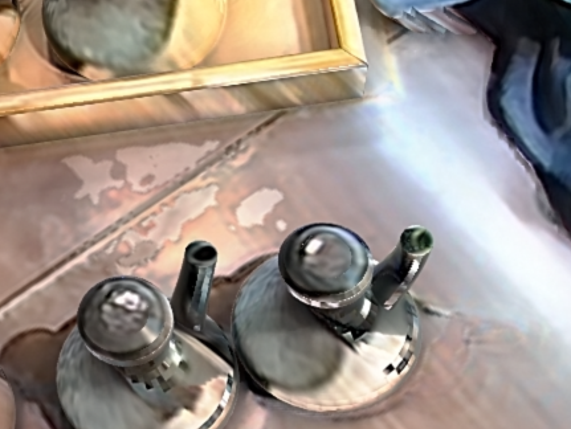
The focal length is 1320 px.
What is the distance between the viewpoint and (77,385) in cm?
53.7

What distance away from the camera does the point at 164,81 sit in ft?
1.950

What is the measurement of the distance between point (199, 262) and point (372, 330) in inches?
3.21

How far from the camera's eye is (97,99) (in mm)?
590

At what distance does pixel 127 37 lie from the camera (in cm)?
59.9

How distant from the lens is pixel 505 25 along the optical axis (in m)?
0.626

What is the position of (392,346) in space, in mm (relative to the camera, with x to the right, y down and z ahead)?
(45, 55, 554)

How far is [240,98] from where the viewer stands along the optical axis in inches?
23.99

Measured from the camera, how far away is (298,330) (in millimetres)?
538

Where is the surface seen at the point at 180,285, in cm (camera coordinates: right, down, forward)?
(-4.2, 2.8, 52.8)

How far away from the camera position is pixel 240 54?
62.8 centimetres

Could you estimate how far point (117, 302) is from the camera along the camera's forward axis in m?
0.491

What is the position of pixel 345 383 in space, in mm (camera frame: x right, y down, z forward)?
(25, 71, 549)
